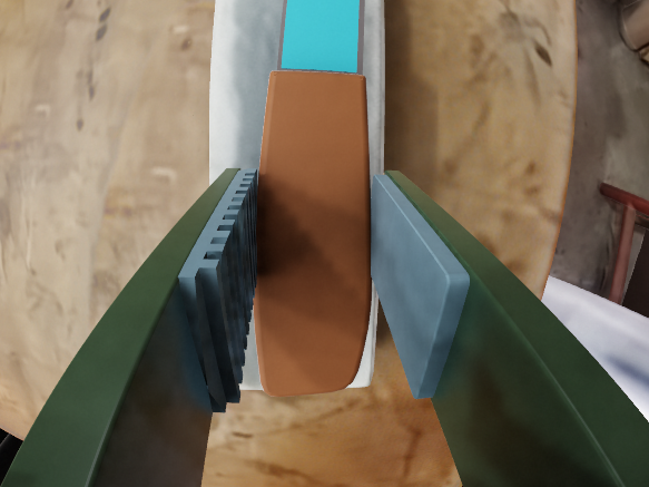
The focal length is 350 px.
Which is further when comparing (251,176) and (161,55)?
(161,55)

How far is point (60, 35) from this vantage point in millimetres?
123

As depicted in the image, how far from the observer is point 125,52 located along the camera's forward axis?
12.9 centimetres

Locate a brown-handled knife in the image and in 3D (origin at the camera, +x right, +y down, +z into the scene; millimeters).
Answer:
(300, 181), at (-6, -14, 77)

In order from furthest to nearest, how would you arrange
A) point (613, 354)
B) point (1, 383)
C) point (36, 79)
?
point (613, 354), point (1, 383), point (36, 79)

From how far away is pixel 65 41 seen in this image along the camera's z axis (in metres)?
0.124

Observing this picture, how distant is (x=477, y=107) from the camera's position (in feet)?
0.472

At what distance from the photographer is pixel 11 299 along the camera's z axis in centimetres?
14.3

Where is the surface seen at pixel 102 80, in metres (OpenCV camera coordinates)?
(-0.105, -0.076, 0.130)

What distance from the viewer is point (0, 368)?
149 millimetres

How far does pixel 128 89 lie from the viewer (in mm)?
132

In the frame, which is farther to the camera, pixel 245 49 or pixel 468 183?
pixel 468 183

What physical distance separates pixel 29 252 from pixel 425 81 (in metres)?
0.216

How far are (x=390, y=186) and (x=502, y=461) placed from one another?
5.5cm

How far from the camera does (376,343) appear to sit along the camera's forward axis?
15.9 centimetres

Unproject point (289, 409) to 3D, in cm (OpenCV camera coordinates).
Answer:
(-1.8, 8.3, 16.2)

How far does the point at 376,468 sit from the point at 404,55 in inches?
8.55

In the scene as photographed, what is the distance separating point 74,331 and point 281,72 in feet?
0.547
